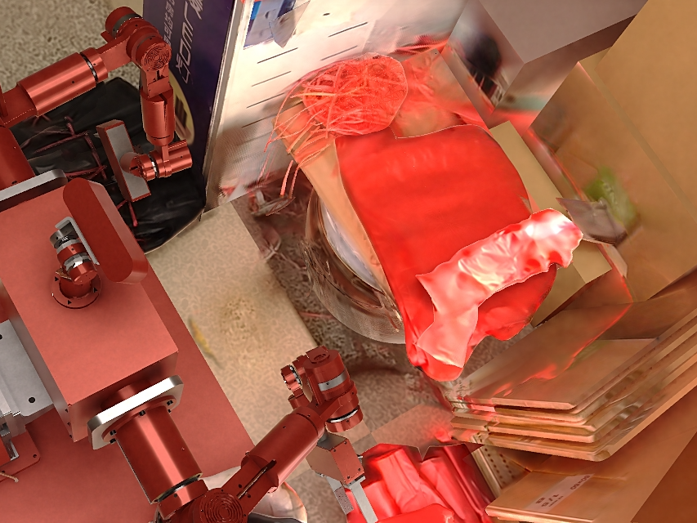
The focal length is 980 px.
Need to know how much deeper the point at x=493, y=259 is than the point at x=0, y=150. 0.33 m
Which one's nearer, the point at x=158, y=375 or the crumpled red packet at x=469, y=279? The point at x=158, y=375
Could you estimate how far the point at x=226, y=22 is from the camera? 1.67 m
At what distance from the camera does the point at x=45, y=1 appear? 2.49 m
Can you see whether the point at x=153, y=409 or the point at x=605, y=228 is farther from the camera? The point at x=605, y=228
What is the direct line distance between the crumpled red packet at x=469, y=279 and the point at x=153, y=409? 0.66 m
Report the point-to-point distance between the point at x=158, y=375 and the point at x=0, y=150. 0.42 m
